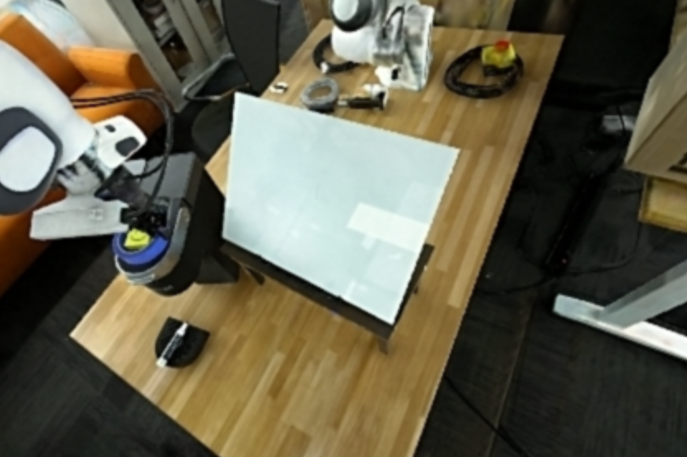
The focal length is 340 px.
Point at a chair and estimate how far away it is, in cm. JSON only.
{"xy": [253, 47], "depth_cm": 145.1}
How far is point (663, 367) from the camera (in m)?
1.21
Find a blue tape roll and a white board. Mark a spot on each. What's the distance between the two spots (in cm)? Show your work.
Blue tape roll: at (119, 248), depth ≈ 61.5 cm
White board: at (365, 213), depth ≈ 53.9 cm
Gap across the image ≈ 44.0 cm
Depth gap = 61.5 − 53.9 = 7.6 cm
Distance = √(gap across the image² + depth gap²) = √(44.0² + 7.6²) = 44.7 cm
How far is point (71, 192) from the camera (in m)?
0.45
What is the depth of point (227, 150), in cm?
118.9
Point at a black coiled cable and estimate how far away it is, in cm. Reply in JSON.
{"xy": [347, 65], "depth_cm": 126.0}
